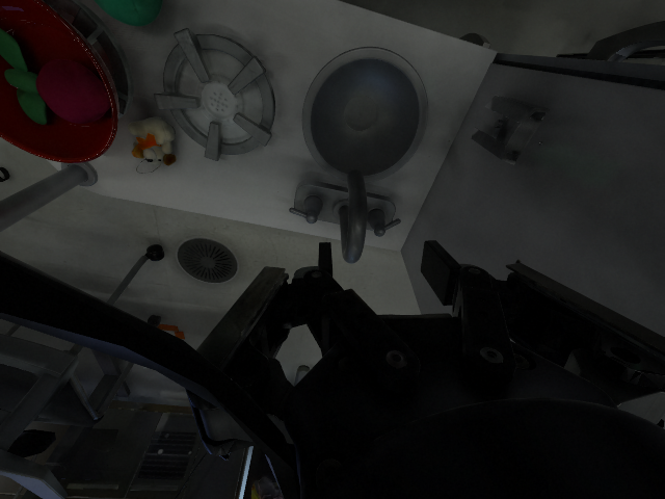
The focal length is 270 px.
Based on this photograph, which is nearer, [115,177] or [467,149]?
[467,149]

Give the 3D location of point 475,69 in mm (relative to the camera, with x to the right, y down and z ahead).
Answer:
(170, -215, 327)

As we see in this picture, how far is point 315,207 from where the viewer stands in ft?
1.274

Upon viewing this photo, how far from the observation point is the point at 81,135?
331 mm

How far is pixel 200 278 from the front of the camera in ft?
3.721

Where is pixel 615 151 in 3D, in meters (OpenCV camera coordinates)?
(0.180, -0.062, 0.175)

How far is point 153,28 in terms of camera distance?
303 millimetres

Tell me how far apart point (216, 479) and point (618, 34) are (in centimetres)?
211.9

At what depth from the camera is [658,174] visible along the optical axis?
0.497 feet

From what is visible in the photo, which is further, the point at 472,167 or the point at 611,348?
the point at 472,167

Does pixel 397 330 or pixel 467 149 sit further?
pixel 467 149

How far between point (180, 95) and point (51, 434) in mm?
1191

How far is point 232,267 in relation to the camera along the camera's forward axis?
110.0cm

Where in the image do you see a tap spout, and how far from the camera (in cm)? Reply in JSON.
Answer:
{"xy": [356, 224], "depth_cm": 27.0}

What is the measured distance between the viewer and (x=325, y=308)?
0.099 meters

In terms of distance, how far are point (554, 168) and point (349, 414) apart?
0.817 feet

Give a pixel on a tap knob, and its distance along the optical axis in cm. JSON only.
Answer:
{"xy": [379, 225], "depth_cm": 39.6}

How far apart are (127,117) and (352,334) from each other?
1.429 ft

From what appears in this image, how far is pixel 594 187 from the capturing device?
18.3 cm
